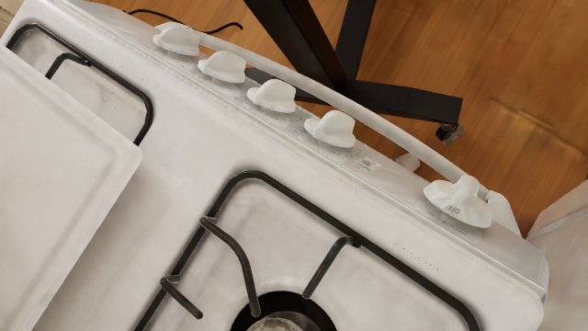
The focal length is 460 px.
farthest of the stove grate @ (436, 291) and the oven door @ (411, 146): The oven door
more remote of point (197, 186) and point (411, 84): Point (411, 84)
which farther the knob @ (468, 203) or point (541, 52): Point (541, 52)
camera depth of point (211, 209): 39.1 centimeters
